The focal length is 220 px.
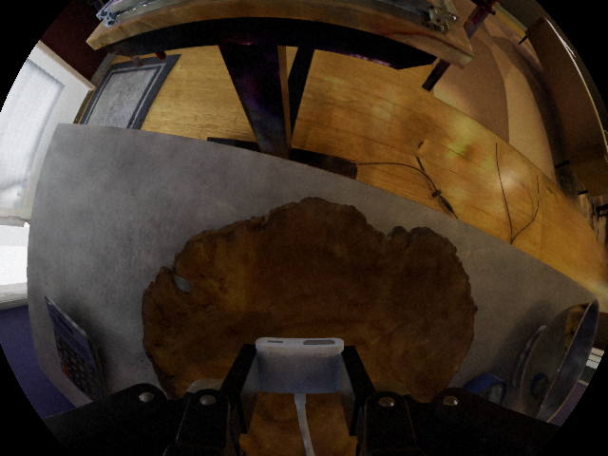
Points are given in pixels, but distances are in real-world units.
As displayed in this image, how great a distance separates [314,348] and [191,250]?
0.081m

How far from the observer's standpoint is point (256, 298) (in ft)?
0.439

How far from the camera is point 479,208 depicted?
98.0 cm

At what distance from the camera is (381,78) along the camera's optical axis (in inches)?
38.93

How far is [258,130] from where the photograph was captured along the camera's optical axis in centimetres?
57.0

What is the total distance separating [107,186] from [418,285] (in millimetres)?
287

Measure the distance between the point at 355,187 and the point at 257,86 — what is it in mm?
337

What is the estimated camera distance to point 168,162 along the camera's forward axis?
166mm

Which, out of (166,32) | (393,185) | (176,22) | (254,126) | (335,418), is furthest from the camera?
(393,185)

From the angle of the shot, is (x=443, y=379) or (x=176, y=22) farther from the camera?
(x=176, y=22)

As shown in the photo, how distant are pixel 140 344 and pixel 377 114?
3.897 feet

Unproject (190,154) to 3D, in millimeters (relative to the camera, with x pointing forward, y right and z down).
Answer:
(167, -97, -63)

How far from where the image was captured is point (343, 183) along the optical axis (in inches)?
6.69

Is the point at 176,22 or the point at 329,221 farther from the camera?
the point at 176,22

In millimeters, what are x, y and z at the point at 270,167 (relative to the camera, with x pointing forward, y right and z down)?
(169, -26, -47)

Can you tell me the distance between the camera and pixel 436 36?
15.9cm

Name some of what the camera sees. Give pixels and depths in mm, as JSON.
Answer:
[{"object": "white cable adapter", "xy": [294, 370], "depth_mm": 82}, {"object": "calculator", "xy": [77, 339], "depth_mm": 129}]

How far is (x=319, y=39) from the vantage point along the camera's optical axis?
22.5 centimetres
